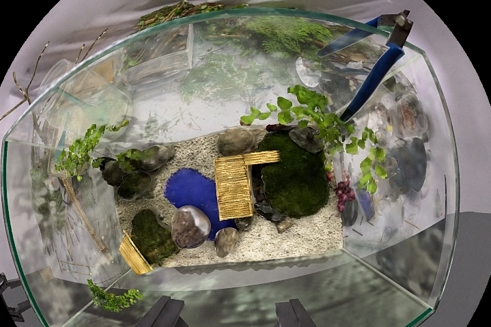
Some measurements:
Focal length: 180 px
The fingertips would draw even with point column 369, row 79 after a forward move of 2.6 centimeters.
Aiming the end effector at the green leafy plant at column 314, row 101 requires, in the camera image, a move up.
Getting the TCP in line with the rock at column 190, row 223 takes 7.7 centimeters to the left and 0.9 centimeters up.
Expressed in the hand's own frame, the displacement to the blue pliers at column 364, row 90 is 11.2 centimeters to the right, 15.1 centimeters up and 3.9 centimeters forward.
